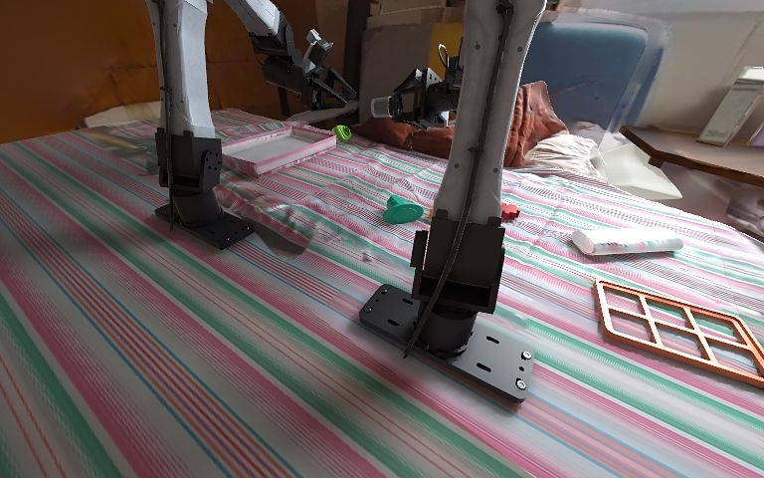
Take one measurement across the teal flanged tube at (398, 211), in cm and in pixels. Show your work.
True size ≈ 6.5 cm
Edges: (387, 207), (417, 220)
Apparent size = √((417 - 387)² + (220 - 207)²) = 33 px
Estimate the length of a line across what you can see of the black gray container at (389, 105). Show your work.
True size ≈ 7.9 cm
Edges: (371, 111), (402, 101)
Apparent size = √((402 - 371)² + (111 - 101)²) = 33 px
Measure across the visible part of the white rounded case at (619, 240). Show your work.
True size ≈ 17.7 cm
Edges: (574, 243), (680, 238)
Apparent size = √((680 - 574)² + (243 - 238)²) = 106 px
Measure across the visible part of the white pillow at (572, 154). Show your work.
True size ≈ 21.6 cm
Edges: (535, 147), (603, 161)
Apparent size = √((603 - 535)² + (161 - 147)²) = 69 px
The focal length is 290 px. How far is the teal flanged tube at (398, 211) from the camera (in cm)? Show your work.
Distance = focal length · true size / apparent size = 290 · 6.5 / 33 = 57.1 cm
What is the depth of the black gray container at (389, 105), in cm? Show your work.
Distance = focal length · true size / apparent size = 290 · 7.9 / 33 = 69.4 cm
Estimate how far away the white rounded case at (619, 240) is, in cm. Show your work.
Distance = focal length · true size / apparent size = 290 · 17.7 / 106 = 48.4 cm
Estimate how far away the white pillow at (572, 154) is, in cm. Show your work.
Distance = focal length · true size / apparent size = 290 · 21.6 / 69 = 90.8 cm
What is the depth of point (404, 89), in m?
0.663
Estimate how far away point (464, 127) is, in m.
0.256
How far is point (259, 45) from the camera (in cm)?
64.4
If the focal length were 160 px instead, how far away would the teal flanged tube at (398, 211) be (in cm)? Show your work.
Distance = focal length · true size / apparent size = 160 · 6.5 / 33 = 31.5 cm
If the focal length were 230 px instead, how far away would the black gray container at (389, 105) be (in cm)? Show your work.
Distance = focal length · true size / apparent size = 230 · 7.9 / 33 = 55.1 cm
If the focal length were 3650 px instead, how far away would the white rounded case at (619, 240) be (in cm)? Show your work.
Distance = focal length · true size / apparent size = 3650 · 17.7 / 106 = 609.5 cm
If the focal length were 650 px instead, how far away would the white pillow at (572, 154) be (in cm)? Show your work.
Distance = focal length · true size / apparent size = 650 · 21.6 / 69 = 203.5 cm
